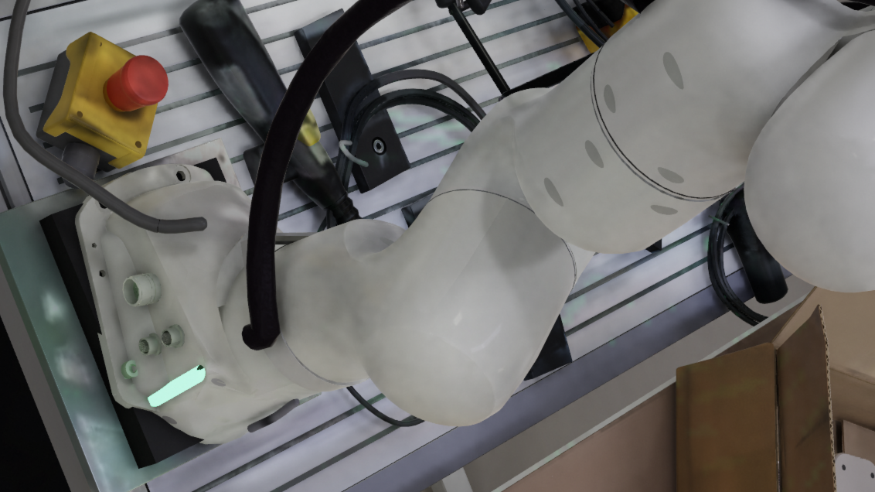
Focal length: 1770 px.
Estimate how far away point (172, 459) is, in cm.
137.5
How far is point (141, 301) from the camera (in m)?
1.301
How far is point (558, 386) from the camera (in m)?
1.697
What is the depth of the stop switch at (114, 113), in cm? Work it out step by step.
Real size ~ 8.7 cm
Edges: (47, 90), (152, 127)
Apparent size = sqrt((152 - 47)**2 + (127 - 90)**2) = 111 px
Distance from the camera = focal length * real size / apparent size = 1770 * 8.7 / 111 = 138.7 cm
